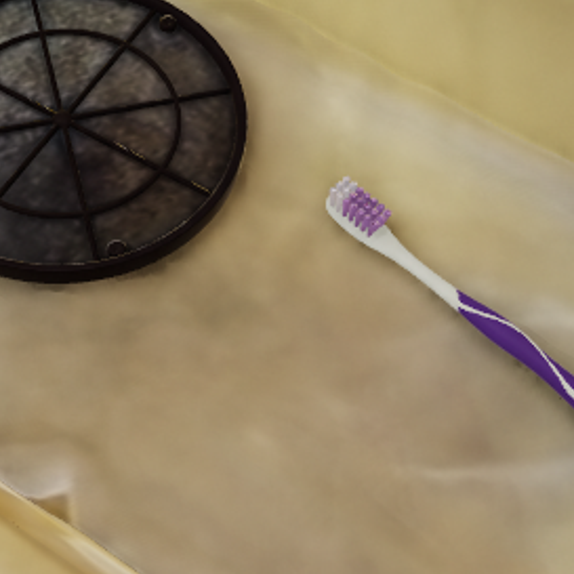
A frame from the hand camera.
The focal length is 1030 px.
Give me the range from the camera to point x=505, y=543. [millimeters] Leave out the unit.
400
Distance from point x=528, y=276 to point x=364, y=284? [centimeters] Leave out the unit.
7.3
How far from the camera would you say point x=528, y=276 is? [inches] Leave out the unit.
18.9
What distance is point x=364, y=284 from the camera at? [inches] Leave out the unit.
18.3
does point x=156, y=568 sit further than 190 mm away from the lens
yep
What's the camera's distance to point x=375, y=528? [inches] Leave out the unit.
14.9
